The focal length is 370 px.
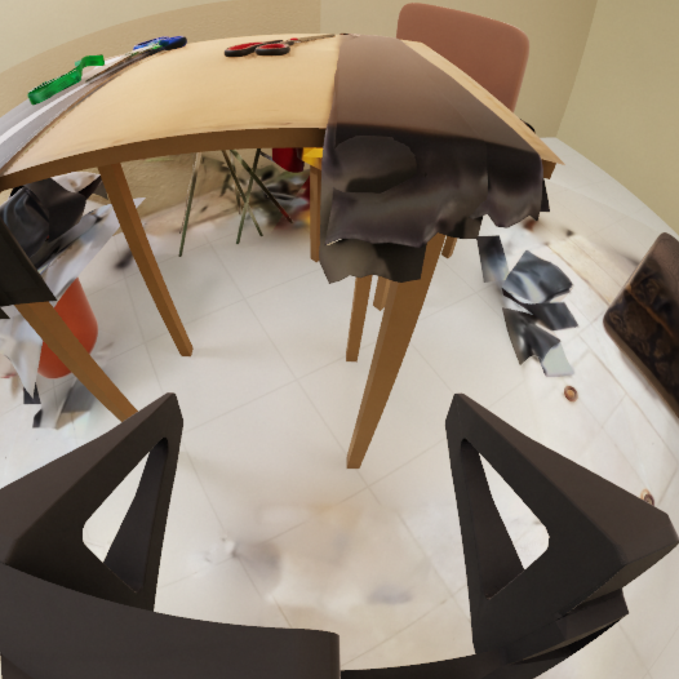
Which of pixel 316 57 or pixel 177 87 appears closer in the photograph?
pixel 177 87

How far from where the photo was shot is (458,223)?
21.6cm

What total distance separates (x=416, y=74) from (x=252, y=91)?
0.544 feet

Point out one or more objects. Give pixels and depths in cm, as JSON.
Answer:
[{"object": "scissors", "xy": [283, 49], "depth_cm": 32.8}, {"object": "grey scrap", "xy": [557, 360], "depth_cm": 124.0}]

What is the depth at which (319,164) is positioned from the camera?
1031mm

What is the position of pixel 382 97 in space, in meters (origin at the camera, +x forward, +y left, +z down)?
(0.229, -0.034, -0.177)

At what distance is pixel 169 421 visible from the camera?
0.338ft

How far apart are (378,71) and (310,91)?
0.098 m

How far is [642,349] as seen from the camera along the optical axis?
120.2 cm

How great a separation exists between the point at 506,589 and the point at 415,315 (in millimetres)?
391

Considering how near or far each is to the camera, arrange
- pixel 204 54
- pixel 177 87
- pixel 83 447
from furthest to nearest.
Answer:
pixel 204 54, pixel 177 87, pixel 83 447

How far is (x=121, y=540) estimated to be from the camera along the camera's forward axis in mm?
82

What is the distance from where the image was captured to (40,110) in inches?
10.44

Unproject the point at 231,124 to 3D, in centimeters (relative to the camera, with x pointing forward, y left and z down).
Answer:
(19.3, 6.4, -13.3)

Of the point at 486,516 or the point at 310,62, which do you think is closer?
the point at 486,516

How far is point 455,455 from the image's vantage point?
108 mm

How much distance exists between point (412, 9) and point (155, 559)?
1.516 m

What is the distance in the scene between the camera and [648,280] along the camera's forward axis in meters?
1.084
